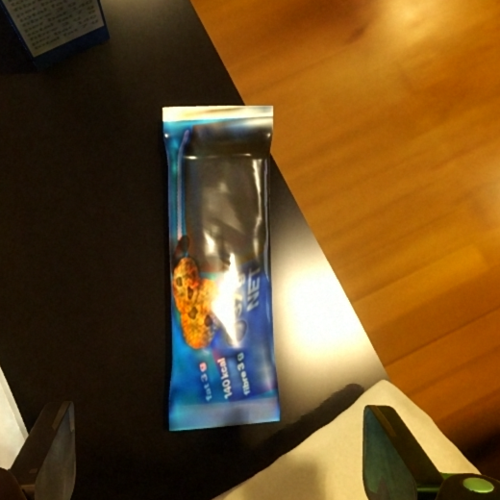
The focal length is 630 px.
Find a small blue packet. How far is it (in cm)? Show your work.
Location: (228, 367)
Opposite edges: (217, 106), (224, 425)
Apparent size = √((224 - 217)² + (425 - 106)²) = 319 px
Real size ≈ 13.7 cm
Depth = focal length · real size / apparent size = 630 · 13.7 / 319 = 27.1 cm
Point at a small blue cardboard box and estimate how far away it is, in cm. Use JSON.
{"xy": [64, 17], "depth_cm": 26.6}
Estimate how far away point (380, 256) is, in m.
1.045
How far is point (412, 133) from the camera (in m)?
1.087
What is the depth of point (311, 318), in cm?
27.6
